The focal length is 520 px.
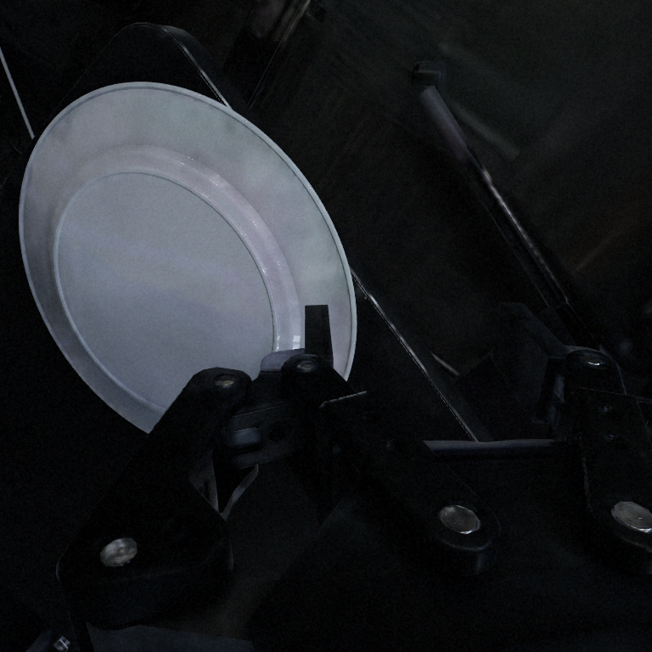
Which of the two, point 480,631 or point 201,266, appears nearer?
point 480,631

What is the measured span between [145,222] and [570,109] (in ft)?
2.476

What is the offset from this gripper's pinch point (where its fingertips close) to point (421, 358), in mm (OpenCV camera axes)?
(14, 14, 54)

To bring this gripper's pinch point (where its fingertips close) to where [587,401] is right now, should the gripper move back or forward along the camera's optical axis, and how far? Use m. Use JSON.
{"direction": "back", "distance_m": 0.072}

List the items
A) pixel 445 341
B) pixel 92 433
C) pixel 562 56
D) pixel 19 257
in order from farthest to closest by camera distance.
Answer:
pixel 445 341, pixel 562 56, pixel 92 433, pixel 19 257

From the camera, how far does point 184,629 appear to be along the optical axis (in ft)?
0.238

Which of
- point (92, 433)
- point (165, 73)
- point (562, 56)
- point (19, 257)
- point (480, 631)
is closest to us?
point (480, 631)

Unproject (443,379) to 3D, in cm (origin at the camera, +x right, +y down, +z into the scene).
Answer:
(5.3, 2.4, 23.5)

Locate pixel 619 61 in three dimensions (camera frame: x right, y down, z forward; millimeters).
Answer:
(412, -371, 729)

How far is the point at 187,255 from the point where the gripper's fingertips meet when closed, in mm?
108

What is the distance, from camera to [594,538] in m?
0.076

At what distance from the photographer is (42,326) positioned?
0.997 feet

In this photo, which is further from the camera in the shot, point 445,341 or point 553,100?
point 445,341

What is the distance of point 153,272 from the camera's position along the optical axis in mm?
239

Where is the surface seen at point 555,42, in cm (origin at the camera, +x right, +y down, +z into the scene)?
(33.0, -40.7, 74.6)

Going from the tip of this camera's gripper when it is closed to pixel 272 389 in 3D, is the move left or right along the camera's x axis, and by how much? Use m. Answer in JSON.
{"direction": "left", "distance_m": 0.041}

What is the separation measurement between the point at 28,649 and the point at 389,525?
1399 mm

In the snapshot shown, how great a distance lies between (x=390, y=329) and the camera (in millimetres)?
222

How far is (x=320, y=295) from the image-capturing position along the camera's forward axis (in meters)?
0.220

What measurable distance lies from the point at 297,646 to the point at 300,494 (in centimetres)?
22.6

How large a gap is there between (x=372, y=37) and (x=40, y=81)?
725mm

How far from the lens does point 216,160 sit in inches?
8.28

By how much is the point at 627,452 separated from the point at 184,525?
7.4 cm

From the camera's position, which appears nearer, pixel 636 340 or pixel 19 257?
pixel 19 257

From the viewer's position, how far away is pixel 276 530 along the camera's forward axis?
0.304 meters

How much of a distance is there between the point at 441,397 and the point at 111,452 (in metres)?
0.220

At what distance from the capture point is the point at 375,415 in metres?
0.096
